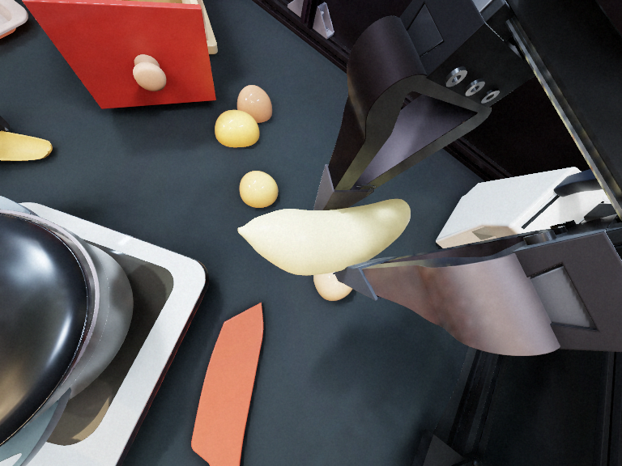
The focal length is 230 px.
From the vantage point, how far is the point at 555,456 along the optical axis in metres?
0.245

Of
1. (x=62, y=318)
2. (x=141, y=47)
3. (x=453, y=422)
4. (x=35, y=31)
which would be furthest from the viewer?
(x=35, y=31)

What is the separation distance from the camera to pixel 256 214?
24.9 cm

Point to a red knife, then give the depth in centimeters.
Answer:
(219, 385), 18.9 centimeters

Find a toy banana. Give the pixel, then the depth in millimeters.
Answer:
(298, 234), 86 millimeters

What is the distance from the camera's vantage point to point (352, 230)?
99mm

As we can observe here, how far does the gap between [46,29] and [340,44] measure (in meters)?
0.321

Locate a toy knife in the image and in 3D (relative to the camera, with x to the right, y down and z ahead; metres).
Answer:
(585, 185), at (0.188, -0.032, 0.159)

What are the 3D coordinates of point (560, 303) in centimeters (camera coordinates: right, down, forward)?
(4.7, 1.3, 4.4)

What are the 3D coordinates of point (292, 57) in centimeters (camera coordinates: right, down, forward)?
(-2.6, -25.5, 33.8)

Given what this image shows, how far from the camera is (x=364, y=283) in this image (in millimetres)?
91

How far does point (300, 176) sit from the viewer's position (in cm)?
27.7

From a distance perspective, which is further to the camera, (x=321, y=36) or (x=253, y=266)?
(x=321, y=36)

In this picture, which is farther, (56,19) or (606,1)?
(606,1)

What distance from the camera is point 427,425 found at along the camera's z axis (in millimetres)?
223

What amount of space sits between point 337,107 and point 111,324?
33.6 cm

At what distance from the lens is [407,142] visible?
9.3cm

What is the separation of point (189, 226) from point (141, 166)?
82mm

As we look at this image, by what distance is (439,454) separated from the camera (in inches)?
7.72

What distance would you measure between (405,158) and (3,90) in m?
0.379
